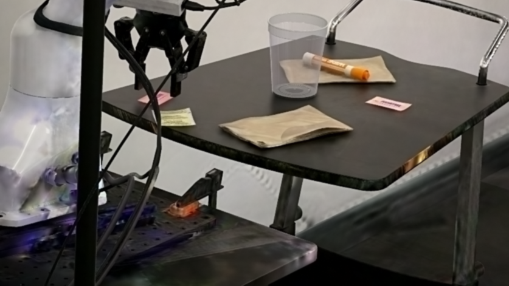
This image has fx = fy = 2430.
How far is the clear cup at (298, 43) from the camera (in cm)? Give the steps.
Actual size ≈ 13.7 cm
Endpoints: (298, 12), (298, 99)
Size in the image = 99 - 12 = 87 px
Distance from the camera = focal length * actual size / size in the image = 2430 * 13.7 / 87 = 382.7 cm
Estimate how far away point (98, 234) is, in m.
3.136
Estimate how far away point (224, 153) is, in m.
3.436
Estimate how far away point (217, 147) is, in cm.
344.1
